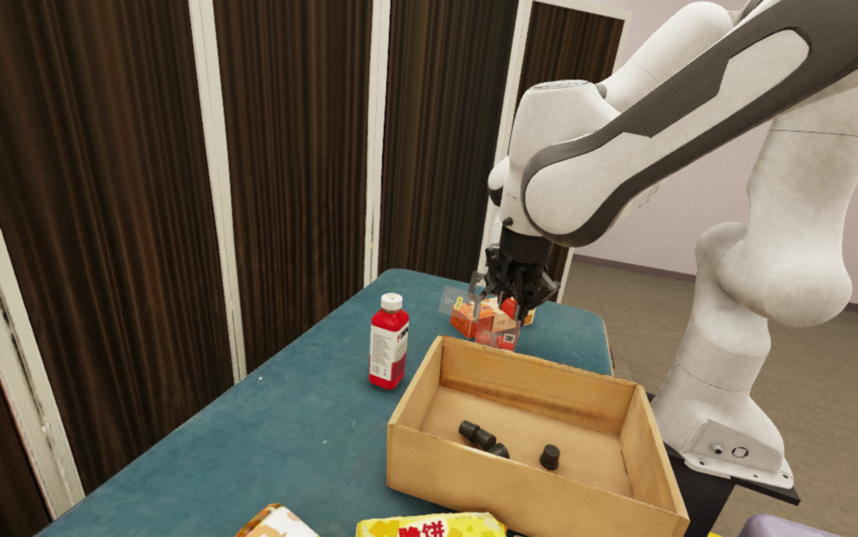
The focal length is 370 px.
The breadth of the red juice bottle at (x=394, y=351) is about 71 mm.
